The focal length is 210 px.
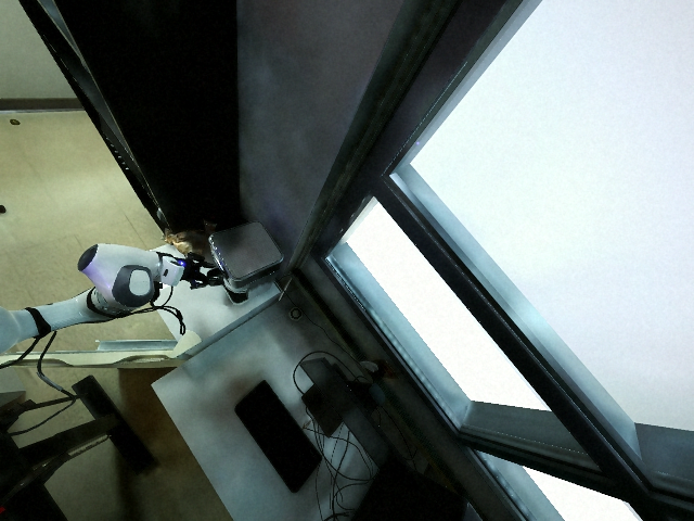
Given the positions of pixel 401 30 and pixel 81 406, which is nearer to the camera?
pixel 401 30

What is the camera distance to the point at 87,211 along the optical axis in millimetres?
1601

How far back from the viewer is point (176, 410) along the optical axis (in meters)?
0.866

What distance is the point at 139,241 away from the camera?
165.7 cm

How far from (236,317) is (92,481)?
124.3 cm

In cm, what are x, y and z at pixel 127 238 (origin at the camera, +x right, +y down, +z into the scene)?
(-170.5, -17.3, 163.4)

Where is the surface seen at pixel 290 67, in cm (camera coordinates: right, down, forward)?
(-13.2, -44.7, 48.8)

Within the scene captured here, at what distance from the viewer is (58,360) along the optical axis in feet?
2.383

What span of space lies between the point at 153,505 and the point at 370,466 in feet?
4.051

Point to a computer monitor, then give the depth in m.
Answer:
(339, 391), 0.742 m

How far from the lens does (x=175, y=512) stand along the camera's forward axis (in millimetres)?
1185

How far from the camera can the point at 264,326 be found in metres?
1.132

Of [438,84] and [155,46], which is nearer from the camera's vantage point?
[438,84]

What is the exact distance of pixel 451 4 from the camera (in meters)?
0.333

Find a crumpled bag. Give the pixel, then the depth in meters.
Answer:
(185, 242), 0.969 meters

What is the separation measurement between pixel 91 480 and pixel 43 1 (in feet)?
6.645

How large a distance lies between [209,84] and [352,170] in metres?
0.475

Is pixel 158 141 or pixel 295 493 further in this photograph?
pixel 295 493

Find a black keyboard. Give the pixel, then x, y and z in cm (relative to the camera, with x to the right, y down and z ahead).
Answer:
(300, 461), at (-20.7, 90.3, 94.5)

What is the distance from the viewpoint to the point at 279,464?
920 mm
